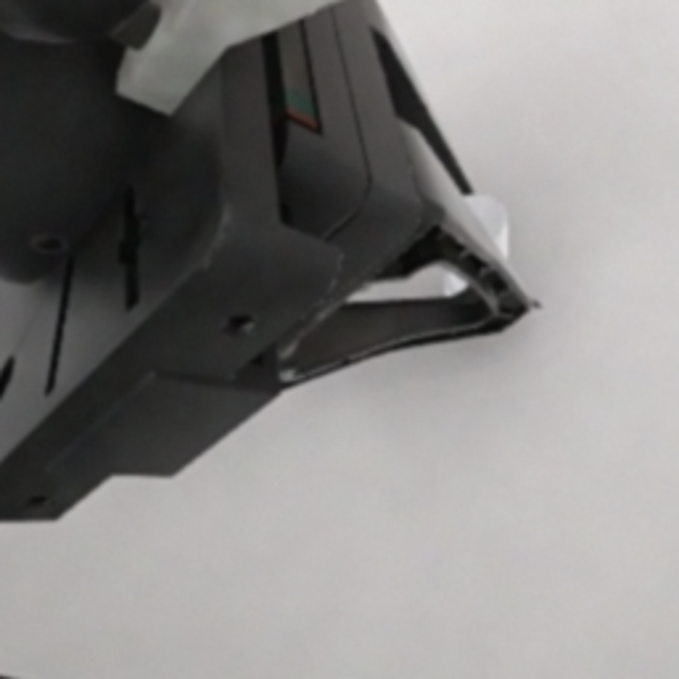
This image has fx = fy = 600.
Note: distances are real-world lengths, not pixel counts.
Prompt: how far away is the spot at 429,339 from the spot at 19,500
Reply in plain English.
Response: About 8.2 cm, straight-line.

Prompt: how far away is the spot at 225,38 from the spot at 112,75
Reply in plain English.
Response: About 1.6 cm, straight-line.

Prompt: how far away is the spot at 146,421 from the spot at 96,107
Reply in plain English.
Response: About 3.5 cm, straight-line.

